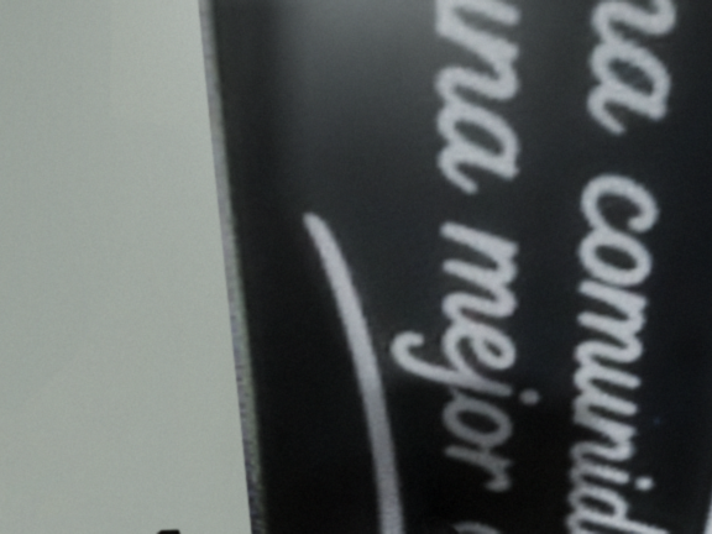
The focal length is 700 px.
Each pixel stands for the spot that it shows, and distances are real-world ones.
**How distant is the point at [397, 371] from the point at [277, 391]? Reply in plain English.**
They're about 16 millimetres apart.

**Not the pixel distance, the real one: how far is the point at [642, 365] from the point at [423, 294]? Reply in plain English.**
Somewhere around 32 millimetres.

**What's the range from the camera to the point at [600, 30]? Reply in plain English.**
It's 78 millimetres away.

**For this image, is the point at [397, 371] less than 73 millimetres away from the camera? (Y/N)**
N

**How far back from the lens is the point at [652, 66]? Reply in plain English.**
Estimated at 80 millimetres.

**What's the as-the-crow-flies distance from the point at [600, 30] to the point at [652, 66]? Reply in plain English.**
8 millimetres or so.

